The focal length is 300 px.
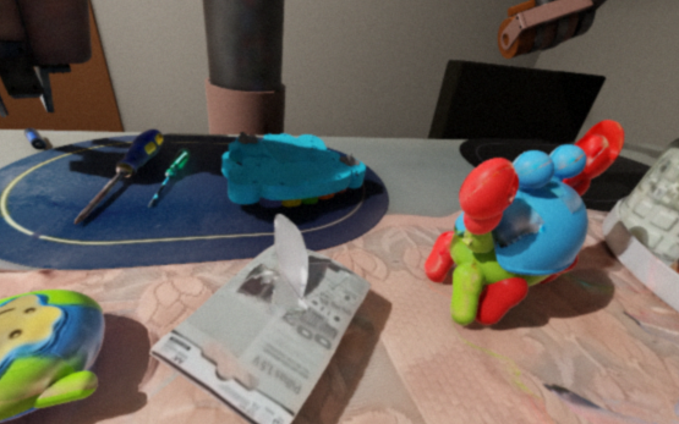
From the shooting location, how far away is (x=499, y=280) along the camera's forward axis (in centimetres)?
22.7

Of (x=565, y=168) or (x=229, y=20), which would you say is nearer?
(x=565, y=168)

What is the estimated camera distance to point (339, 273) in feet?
0.737

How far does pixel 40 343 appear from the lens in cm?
13.9

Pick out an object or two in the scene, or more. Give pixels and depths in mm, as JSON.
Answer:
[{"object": "blue toy elephant piano", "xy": [259, 182], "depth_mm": 310}, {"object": "opened grey packet", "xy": [247, 326], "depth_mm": 177}, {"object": "toy phone", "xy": [38, 335], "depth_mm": 141}, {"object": "blue toy crab", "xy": [499, 237], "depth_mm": 216}, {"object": "green screwdriver", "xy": [179, 163], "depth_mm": 369}, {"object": "white round tray", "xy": [622, 241], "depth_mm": 351}]

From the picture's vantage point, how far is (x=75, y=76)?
5.133ft

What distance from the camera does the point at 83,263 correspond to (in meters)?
0.232

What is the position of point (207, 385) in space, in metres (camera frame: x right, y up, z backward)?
(-0.068, -0.089, -0.149)

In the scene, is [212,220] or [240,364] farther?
[212,220]

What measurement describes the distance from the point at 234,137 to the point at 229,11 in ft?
0.805

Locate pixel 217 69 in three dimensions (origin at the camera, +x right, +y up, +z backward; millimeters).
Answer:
(-249, 287, -611)

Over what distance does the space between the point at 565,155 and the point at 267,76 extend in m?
0.562

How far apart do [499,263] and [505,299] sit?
1.15 inches

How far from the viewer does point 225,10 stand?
0.551 m

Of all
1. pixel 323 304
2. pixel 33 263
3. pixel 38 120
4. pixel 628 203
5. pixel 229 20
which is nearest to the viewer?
pixel 323 304

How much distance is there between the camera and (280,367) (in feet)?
0.536

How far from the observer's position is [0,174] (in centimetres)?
31.6

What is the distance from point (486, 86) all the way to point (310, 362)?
2.562 ft
